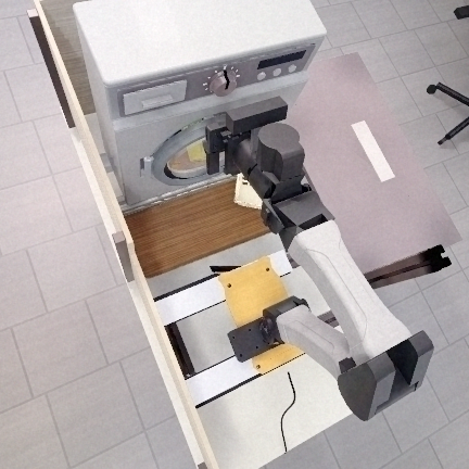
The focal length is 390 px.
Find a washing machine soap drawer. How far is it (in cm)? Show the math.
Position in the image: (146, 100)
Edges: (123, 104), (185, 89)
Apparent size = sqrt((185 - 123)^2 + (104 - 89)^2) = 64 px
Physical size ≈ 9.9 cm
Distance from the camera = focal length * physical size / apparent size = 390 * 9.9 / 64 = 60.3 cm
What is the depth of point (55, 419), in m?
1.571
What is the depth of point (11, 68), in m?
1.954
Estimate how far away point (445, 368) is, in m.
1.985
